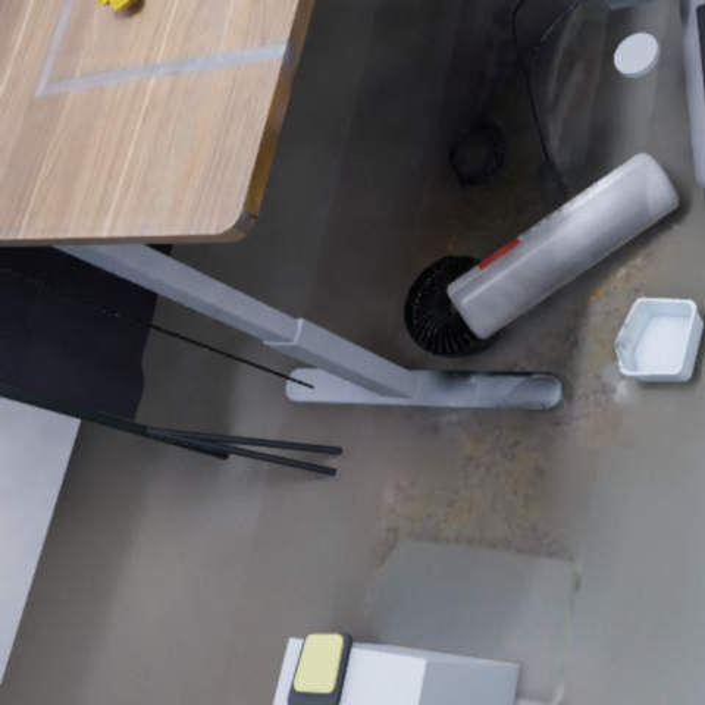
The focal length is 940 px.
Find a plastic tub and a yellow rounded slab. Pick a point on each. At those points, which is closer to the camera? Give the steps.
Plastic tub: at (652, 347), depth: about 166.1 cm
Yellow rounded slab: at (315, 658), depth: about 144.8 cm
Depths: 144.8 < 166.1
Answer: yellow rounded slab
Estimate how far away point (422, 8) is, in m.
2.235
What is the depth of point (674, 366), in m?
1.628
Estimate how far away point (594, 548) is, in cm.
161.0
